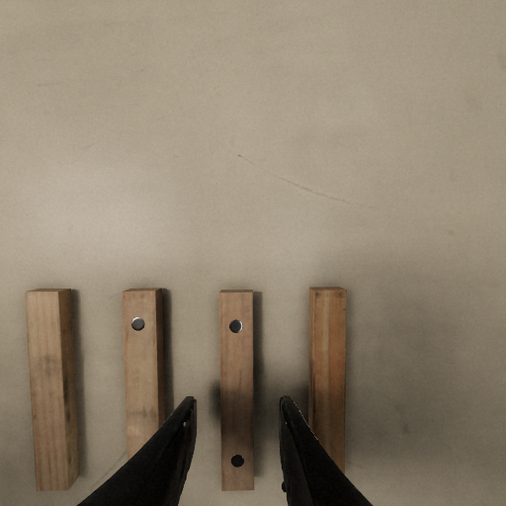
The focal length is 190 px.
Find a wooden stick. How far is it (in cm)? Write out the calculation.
Location: (237, 372)
Opposite edges: (235, 289), (238, 489)
Size in the image = √((238 − 235)² + (489 − 289)²) = 200 px
Actual size ≈ 11.0 cm
Distance from the camera = focal length × actual size / size in the image = 190 × 11.0 / 200 = 10.4 cm
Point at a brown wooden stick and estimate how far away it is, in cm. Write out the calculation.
Location: (322, 371)
Opposite edges: (308, 380), (345, 380)
Size in the image = 345 − 308 = 37 px
Actual size ≈ 1.9 cm
Distance from the camera = focal length × actual size / size in the image = 190 × 1.9 / 37 = 9.8 cm
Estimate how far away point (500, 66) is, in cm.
10.2
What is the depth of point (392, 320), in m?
0.107
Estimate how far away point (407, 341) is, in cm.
10.8
